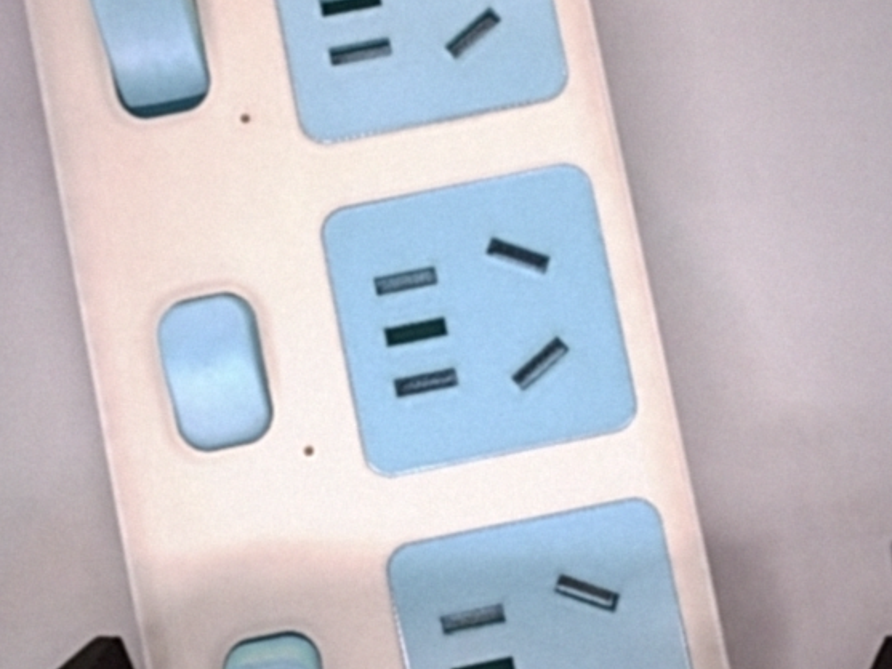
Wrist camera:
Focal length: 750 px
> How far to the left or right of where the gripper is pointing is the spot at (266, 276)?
0.029 m to the left
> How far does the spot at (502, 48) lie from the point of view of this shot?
about 0.093 m
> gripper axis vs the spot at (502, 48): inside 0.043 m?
no
